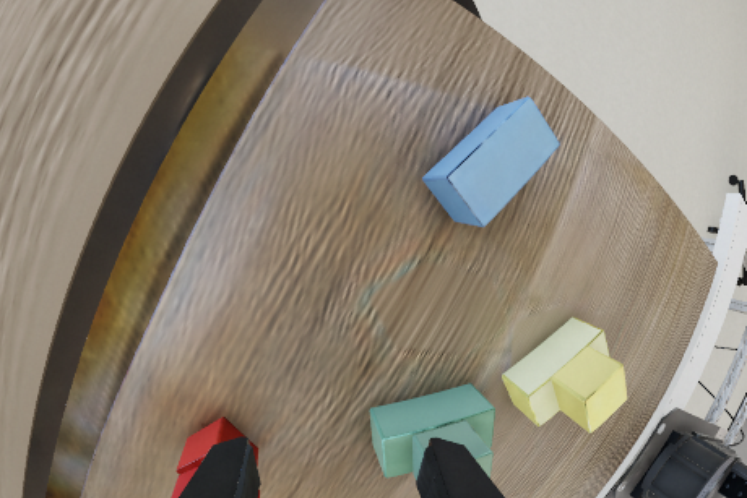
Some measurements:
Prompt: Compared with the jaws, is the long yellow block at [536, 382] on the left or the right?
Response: right

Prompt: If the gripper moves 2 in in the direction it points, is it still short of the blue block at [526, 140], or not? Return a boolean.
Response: True

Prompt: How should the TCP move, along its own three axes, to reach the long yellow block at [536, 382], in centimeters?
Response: right 10.8, down 3.5, forward 6.3

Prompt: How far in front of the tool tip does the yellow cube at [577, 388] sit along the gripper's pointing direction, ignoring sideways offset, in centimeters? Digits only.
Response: 4.1

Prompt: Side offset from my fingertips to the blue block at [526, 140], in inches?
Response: right 3.4

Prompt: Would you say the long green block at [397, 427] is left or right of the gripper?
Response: right

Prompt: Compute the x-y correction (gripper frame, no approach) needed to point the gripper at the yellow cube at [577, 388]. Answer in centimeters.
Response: right 11.9, down 2.4

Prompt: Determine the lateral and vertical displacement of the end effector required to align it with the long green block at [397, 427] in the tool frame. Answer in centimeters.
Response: right 3.0, down 4.6

